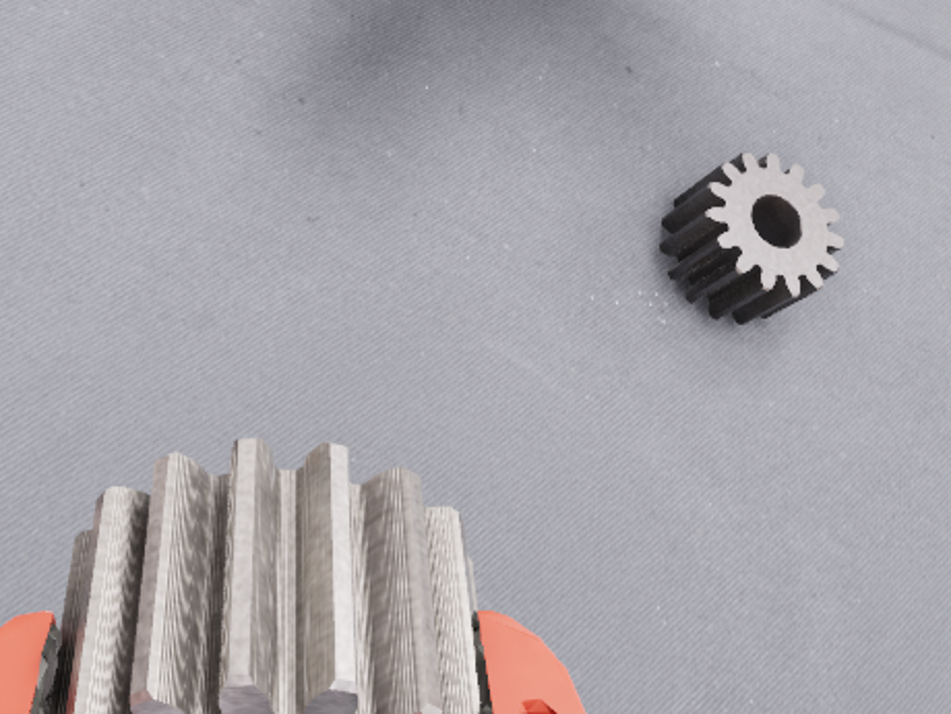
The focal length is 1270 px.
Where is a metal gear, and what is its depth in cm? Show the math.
Position in the image: (714, 226)
Endpoints: (677, 281), (822, 196)
Span in pixels = √((822 − 677)² + (281 − 196)²) = 168 px
Physical span ≈ 4.5 cm
Distance from the camera = focal length × physical span / span in pixels = 1270 × 4.5 / 168 = 34.0 cm
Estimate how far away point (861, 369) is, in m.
0.362
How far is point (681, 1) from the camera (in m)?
0.397
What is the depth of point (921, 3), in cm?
42.6
